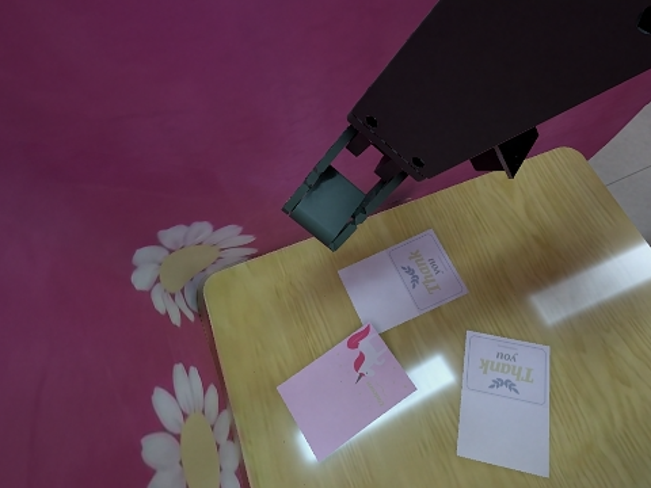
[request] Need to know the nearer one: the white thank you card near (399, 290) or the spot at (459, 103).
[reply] the spot at (459, 103)
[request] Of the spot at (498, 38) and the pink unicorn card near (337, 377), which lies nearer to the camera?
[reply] the spot at (498, 38)
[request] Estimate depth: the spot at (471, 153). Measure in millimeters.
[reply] approx. 123 millimeters
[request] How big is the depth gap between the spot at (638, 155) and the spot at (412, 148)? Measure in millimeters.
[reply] approx. 1212 millimeters
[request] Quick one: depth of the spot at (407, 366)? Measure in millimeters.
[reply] approx. 464 millimeters
